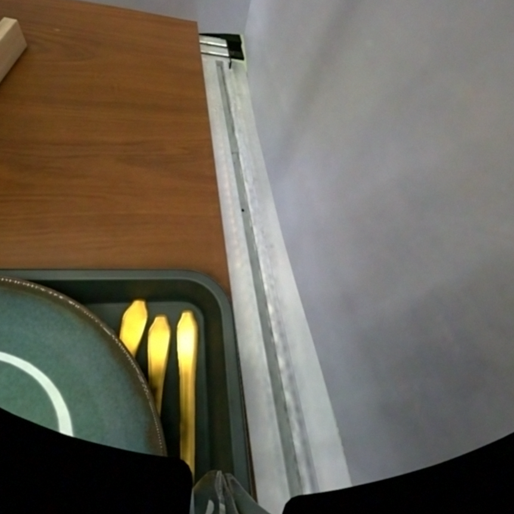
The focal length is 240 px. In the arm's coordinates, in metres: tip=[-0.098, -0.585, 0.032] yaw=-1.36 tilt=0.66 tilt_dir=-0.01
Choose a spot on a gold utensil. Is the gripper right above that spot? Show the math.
Gold utensil: pixel (188, 424)
Spot straight below the gripper: (204, 437)
Error right in the image ≈ -0.010 m
Error up in the image ≈ 0.007 m
Image right, in the arm's axes = (cos(yaw), sin(yaw)) = (cos(-1.36), sin(-1.36)) = (0.209, -0.978)
Image up, in the arm's axes = (-sin(yaw), cos(yaw)) = (0.978, 0.209)
Move = error right × image right + error up × image up = -0.010 × (0.209, -0.978) + 0.007 × (0.978, 0.209) = (0.005, 0.011) m
New position = tip + move = (-0.098, -0.585) + (0.005, 0.011) = (-0.093, -0.574) m
Length of the move = √(0.005² + 0.011²) = 0.012 m
Lined up (within 0.02 m)? 0.012 < 0.02, so yes
